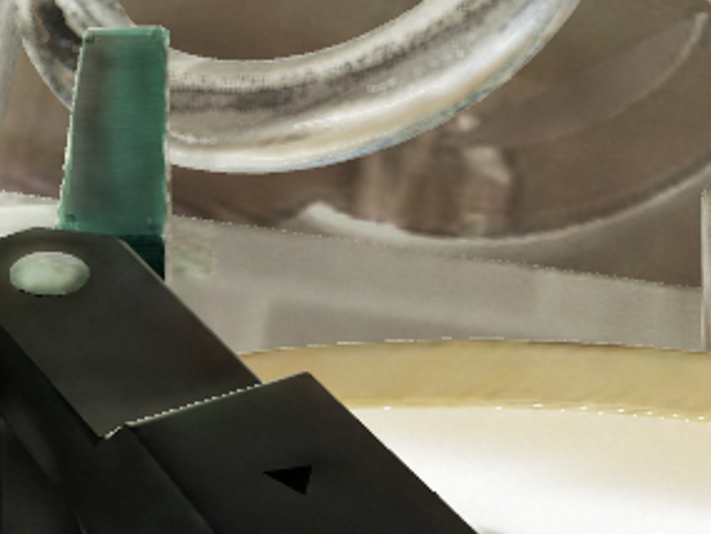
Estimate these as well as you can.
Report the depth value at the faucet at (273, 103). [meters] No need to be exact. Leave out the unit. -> 0.30
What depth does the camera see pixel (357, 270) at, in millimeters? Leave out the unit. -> 403
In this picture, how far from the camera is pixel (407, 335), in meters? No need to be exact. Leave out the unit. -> 0.40
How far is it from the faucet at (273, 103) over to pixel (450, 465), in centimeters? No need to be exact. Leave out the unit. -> 7
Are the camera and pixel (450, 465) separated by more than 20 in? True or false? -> false
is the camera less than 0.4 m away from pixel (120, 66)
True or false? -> true
